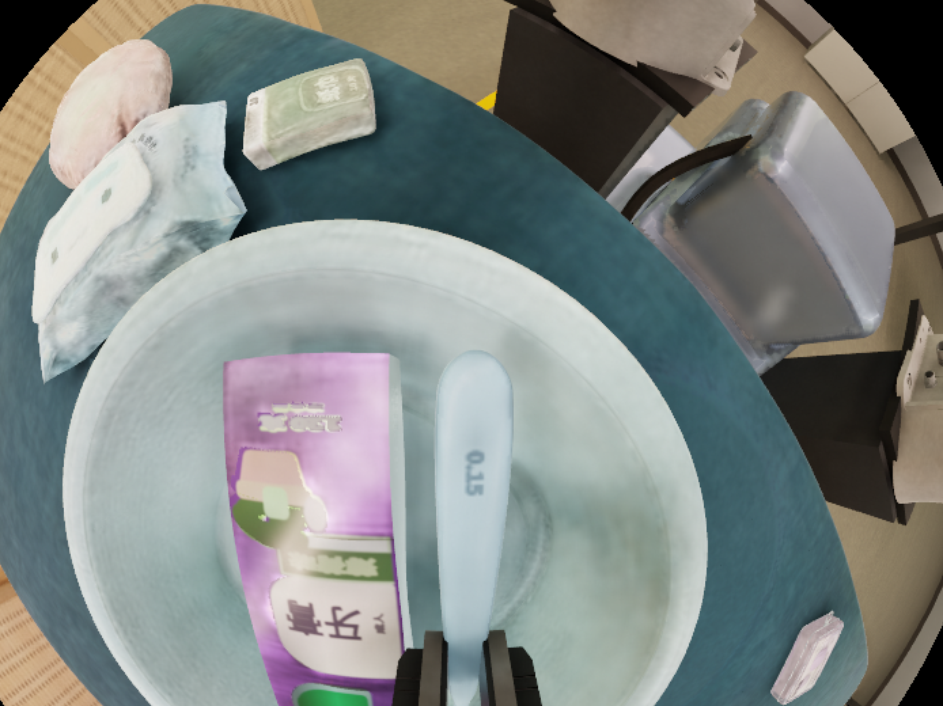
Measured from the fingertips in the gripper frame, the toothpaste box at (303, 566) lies 5.0 centimeters left, 2.0 centimeters up and 2.0 centimeters forward.
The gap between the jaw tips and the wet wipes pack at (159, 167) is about 26.0 centimeters.
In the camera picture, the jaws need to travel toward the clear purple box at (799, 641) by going down.
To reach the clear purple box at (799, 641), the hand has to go right.
